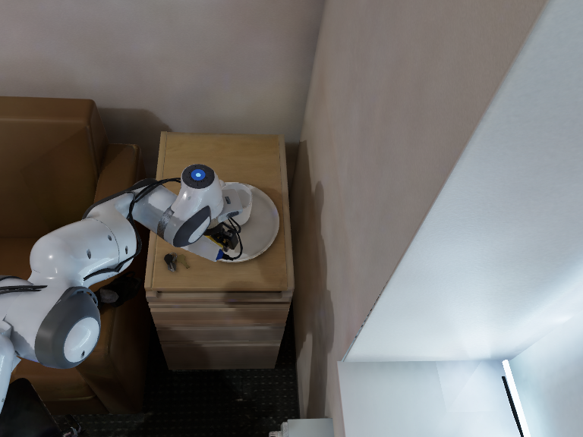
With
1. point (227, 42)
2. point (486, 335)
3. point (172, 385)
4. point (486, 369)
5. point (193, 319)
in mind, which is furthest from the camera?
point (172, 385)

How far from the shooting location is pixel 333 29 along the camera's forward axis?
1352 mm

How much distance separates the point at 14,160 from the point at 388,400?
124.4 centimetres

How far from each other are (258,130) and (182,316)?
0.792 m

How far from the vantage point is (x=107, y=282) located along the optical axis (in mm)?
1360

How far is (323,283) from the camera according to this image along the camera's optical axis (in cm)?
144.9

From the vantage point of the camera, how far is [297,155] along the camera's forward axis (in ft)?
6.672

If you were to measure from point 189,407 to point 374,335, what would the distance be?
105.5 cm

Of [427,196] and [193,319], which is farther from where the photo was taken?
[193,319]

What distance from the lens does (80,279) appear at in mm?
782

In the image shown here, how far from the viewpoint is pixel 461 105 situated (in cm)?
61.1

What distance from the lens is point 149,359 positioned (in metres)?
1.951

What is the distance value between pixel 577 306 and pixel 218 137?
3.574ft

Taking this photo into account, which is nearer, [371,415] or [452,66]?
[452,66]

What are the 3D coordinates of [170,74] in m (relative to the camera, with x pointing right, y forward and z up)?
(-0.398, 1.665, 0.472)

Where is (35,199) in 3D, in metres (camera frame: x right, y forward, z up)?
(-0.806, 1.579, 0.061)

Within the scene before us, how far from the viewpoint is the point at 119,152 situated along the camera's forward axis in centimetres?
161.6
